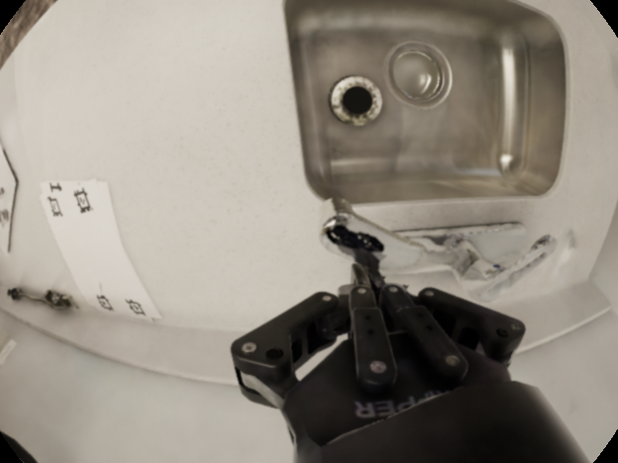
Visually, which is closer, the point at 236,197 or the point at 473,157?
the point at 236,197

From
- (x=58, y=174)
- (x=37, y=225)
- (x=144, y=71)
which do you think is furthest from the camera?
(x=37, y=225)

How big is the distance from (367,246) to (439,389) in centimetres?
8.3

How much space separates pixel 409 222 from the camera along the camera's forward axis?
0.28m

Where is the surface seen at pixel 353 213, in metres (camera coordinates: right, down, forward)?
(0.023, -0.009, 0.128)

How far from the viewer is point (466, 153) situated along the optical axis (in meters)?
0.37

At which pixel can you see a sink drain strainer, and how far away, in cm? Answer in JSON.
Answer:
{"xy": [365, 99], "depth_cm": 32.0}

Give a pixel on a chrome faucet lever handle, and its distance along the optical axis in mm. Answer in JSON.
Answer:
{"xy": [491, 280], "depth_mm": 183}

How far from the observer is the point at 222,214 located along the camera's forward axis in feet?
0.95

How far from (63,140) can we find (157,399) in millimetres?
423

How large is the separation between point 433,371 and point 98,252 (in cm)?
48.6

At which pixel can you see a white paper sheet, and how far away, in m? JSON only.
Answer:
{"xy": [67, 208], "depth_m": 0.292}

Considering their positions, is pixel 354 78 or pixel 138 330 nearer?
pixel 354 78

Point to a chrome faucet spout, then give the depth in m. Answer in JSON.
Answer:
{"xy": [378, 250], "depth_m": 0.135}

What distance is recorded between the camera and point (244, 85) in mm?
218

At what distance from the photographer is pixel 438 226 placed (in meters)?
0.28

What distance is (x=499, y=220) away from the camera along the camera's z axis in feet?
0.89

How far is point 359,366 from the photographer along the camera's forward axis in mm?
69

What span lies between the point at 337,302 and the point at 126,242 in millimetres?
360

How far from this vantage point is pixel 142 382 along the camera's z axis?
30.0 centimetres

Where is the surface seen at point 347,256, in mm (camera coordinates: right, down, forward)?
(21, 14, 138)
